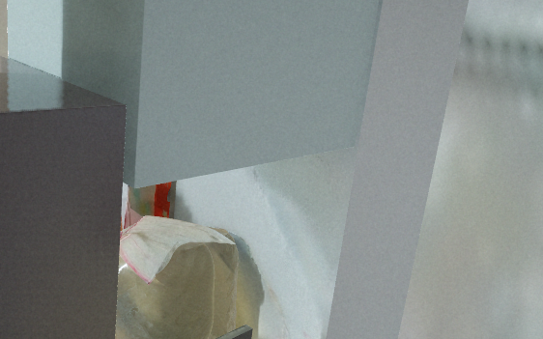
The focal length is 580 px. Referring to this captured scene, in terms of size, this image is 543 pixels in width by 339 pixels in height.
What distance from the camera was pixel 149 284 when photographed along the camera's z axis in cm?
112.6

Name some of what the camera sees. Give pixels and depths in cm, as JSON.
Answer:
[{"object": "white cloth", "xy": [137, 245], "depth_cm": 114.7}]

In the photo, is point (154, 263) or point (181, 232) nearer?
point (154, 263)

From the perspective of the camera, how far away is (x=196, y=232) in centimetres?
123.7

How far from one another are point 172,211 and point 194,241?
27.8cm

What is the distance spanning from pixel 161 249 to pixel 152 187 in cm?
72.1

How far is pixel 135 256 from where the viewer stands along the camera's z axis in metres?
1.141

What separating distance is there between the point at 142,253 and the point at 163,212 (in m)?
0.691

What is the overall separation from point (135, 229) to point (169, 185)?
1.824 feet

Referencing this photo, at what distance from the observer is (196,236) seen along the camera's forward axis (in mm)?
1225

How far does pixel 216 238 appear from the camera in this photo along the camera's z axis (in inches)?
49.17

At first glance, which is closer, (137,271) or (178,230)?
(137,271)

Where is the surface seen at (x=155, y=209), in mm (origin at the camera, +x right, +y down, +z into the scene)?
(-365, 124, 1854)

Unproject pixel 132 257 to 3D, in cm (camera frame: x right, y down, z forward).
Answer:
(-26.8, 17.0, 114.3)

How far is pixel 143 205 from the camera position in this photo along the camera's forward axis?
1885mm

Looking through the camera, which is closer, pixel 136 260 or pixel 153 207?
pixel 136 260

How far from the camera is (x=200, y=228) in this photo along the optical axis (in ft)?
4.127

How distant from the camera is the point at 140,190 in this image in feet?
6.155
